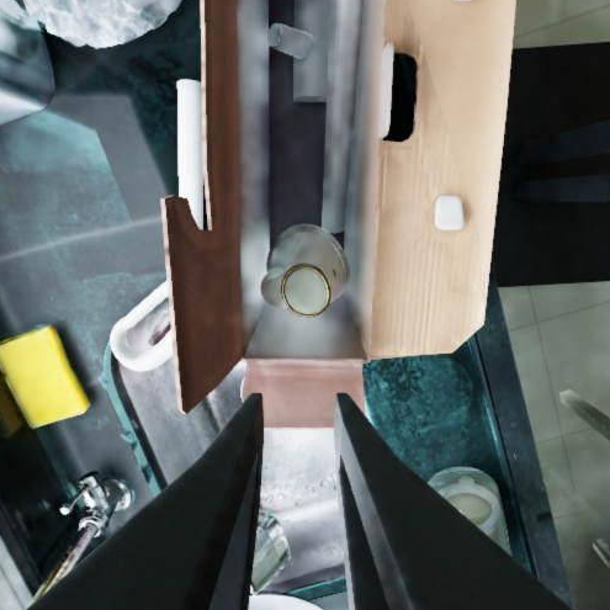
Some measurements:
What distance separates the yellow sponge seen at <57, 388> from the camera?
Approximately 19.3 inches
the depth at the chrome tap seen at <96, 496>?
Approximately 20.1 inches
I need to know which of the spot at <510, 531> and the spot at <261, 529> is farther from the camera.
The spot at <510, 531>
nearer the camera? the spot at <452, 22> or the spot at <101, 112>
The spot at <452, 22>
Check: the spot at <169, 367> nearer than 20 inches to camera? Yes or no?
No
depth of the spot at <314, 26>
Approximately 15.1 inches
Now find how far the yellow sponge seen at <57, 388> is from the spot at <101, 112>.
Approximately 12.7 inches
